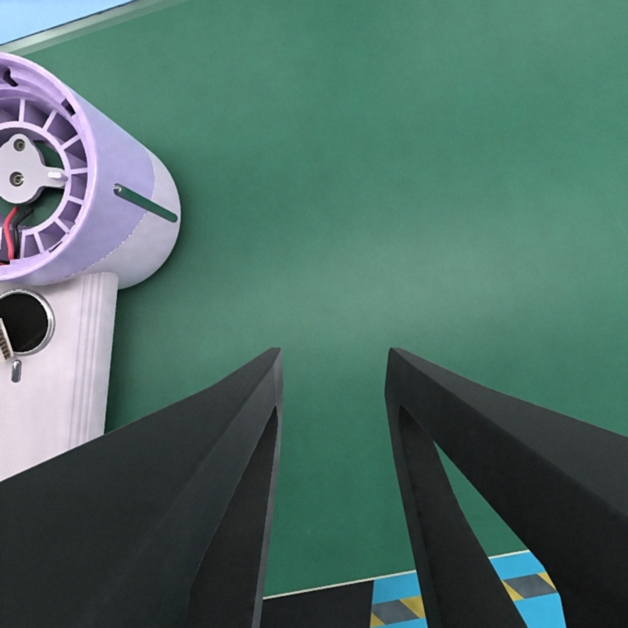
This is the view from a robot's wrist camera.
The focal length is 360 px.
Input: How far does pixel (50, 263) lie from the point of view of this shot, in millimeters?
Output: It's 103 millimeters away.
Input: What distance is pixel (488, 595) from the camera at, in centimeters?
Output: 5.7 centimeters, roughly.
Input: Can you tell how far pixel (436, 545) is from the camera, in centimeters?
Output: Pixel (436, 545) sits about 6.2 centimeters away.
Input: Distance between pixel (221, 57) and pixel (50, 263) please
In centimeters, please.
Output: Just about 12.8 centimeters.
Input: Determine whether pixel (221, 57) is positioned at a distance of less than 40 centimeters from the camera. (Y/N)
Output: Y
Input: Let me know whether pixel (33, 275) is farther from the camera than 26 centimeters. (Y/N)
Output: N
